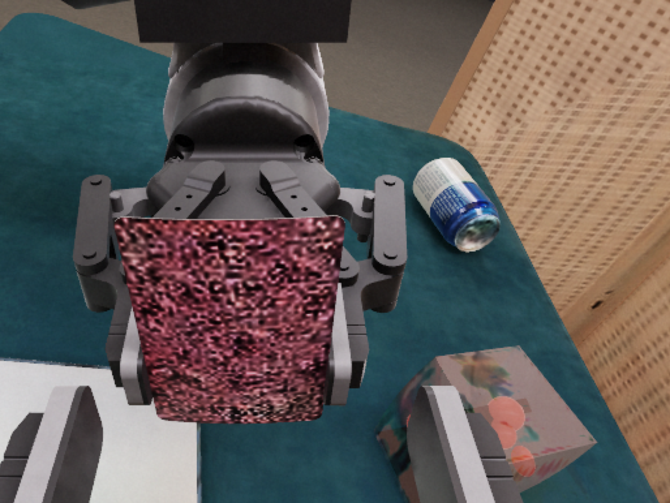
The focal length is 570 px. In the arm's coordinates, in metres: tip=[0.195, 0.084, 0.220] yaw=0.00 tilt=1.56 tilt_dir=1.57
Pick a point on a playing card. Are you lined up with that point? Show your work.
Playing card: at (265, 278)
Spot straight below the gripper: below the picture
Offset right in the picture: about 0.000 m
Offset up in the picture: about 0.034 m
Picture right, in the arm's axes = (cos(yaw), sin(yaw)) = (cos(0.00), sin(0.00)) = (1.000, 0.000)
Picture up, in the arm's axes = (-sin(yaw), cos(yaw)) = (0.000, 1.000)
Move = offset right * picture right + offset up * picture up = 0.000 * (1.000, 0.000) + 0.034 * (0.000, 1.000) = (0.000, 0.034) m
Goal = tip + move = (0.195, 0.084) + (0.000, 0.034) = (0.195, 0.118) m
Distance to move = sqrt(0.000^2 + 0.034^2) = 0.034 m
Lined up (within 0.02 m)? 0.034 >= 0.02, so no
